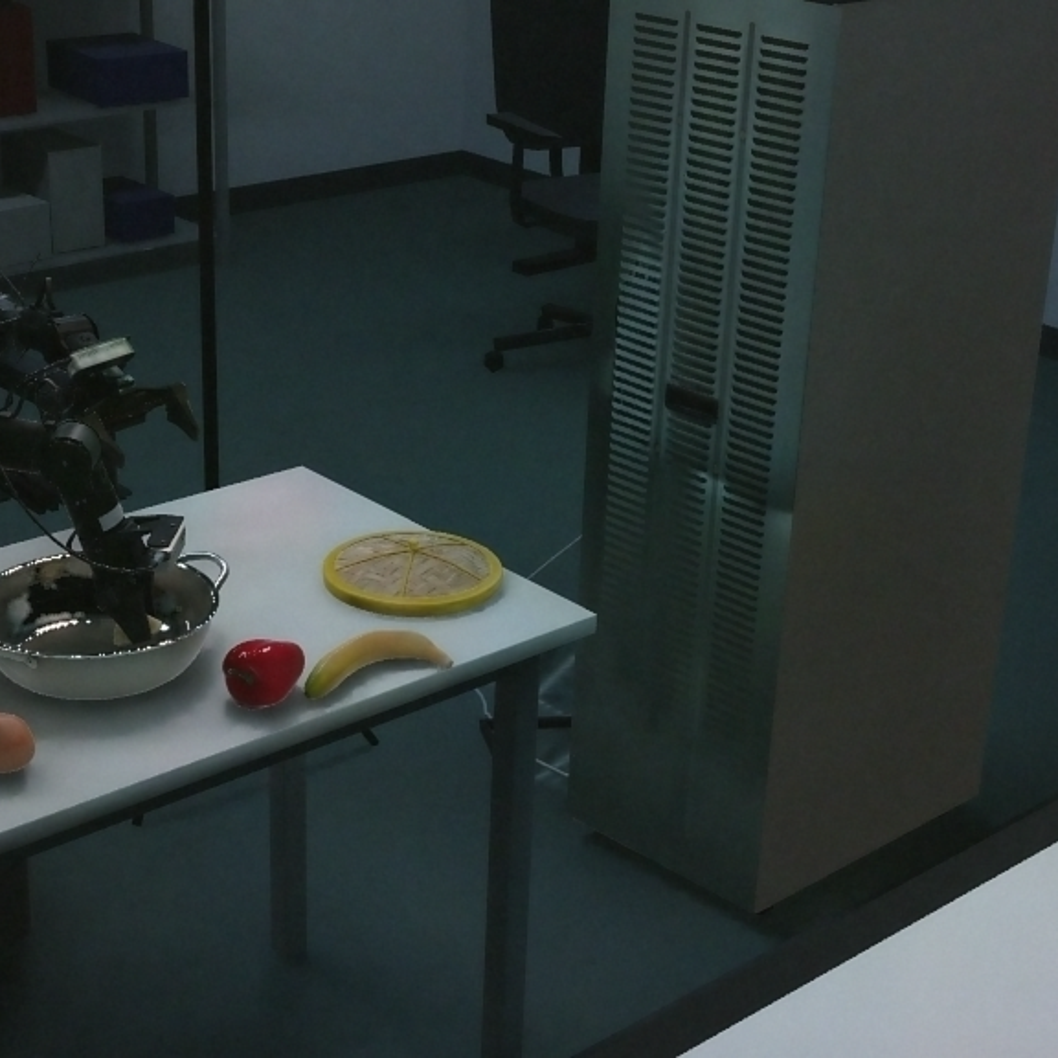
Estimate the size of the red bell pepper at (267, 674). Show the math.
Real size ≈ 8.5 cm
Edges: (224, 674), (303, 674)
Size in pixels = 303 - 224 = 79 px
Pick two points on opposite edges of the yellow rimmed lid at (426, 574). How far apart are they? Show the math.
Real size ≈ 22.0 cm
Edges: (323, 574), (502, 574)
Size in pixels = 502 - 323 = 179 px
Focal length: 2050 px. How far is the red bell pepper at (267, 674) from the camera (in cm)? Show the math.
Distance = focal length × real size / size in pixels = 2050 × 8.5 / 79 = 220.6 cm
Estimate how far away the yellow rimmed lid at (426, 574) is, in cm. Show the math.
Distance = focal length × real size / size in pixels = 2050 × 22.0 / 179 = 252.0 cm
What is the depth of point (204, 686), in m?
2.263
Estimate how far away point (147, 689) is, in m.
2.236
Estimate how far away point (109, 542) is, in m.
2.258
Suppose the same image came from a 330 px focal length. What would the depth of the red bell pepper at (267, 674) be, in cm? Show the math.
Distance = focal length × real size / size in pixels = 330 × 8.5 / 79 = 35.5 cm
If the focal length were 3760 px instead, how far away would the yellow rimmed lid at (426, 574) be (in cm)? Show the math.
Distance = focal length × real size / size in pixels = 3760 × 22.0 / 179 = 462.1 cm
